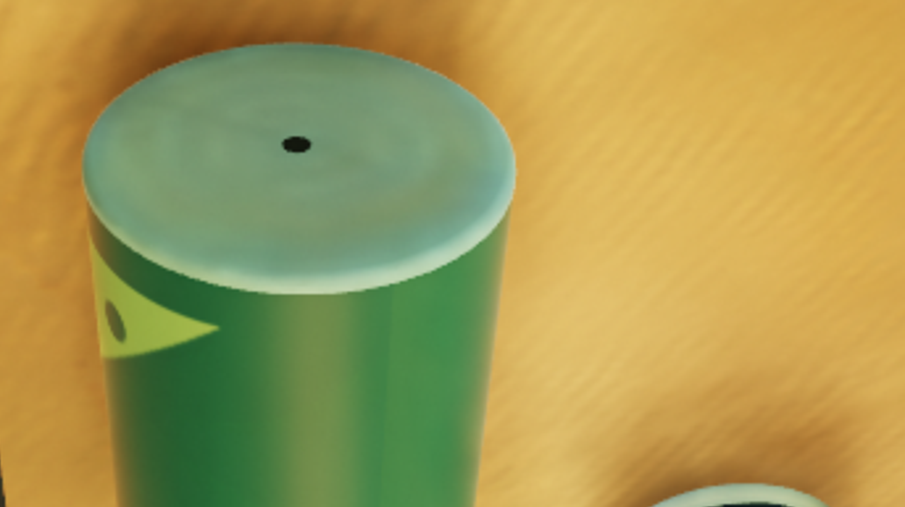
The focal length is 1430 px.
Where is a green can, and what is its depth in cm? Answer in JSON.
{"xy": [359, 208], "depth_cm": 12.4}
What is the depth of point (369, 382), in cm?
12.5
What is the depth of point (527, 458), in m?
0.19
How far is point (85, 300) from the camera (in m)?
0.17
